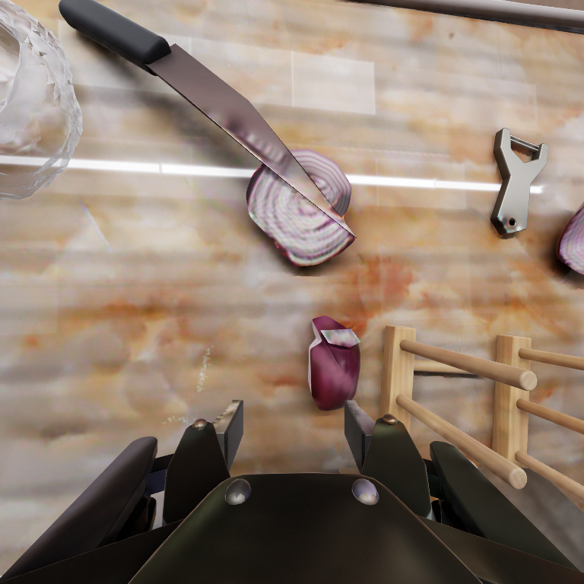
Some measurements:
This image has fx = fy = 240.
The estimated distance from the metal peeler at (518, 189) to the wooden rack at (509, 447) is 23 cm.
Between the point at (92, 326) and the metal peeler at (518, 189), the nearer to the camera turns out to be the point at (92, 326).
The direct distance between the kitchen knife at (184, 68) and the point at (286, 65) works out to 9 cm.
A string stretched from the point at (217, 328) to the point at (103, 423) would measure 10 cm.
The point at (92, 326) lies at a distance from the point at (383, 6) of about 37 cm.
